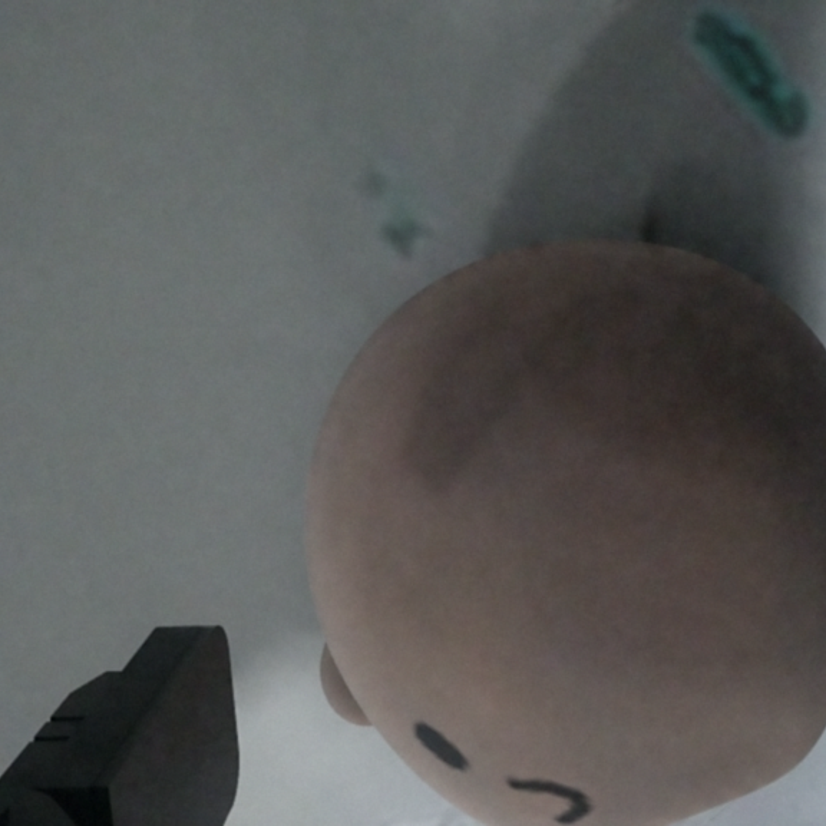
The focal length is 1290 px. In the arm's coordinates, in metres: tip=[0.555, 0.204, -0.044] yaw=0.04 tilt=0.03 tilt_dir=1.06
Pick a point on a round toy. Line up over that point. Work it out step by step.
Round toy: at (667, 494)
Where the gripper would land: (601, 631)
Offset right in the image ≈ 0.009 m
Offset up in the image ≈ 0.017 m
Image right, in the arm's axes = (cos(yaw), sin(yaw)) = (cos(0.04), sin(0.04)) = (0.999, 0.040)
Image up, in the arm's axes = (-sin(yaw), cos(yaw)) = (-0.040, 0.999)
Move = offset right * image right + offset up * image up = 0.009 * (0.999, 0.040) + 0.017 * (-0.040, 0.999) = (0.008, 0.017) m
Target = tip + move = (0.555, 0.204) + (0.008, 0.017) = (0.563, 0.221) m
Distance to move = sqrt(0.008^2 + 0.017^2) = 0.019 m
Lined up before moving (within 0.02 m)? 0.019 < 0.02, so yes
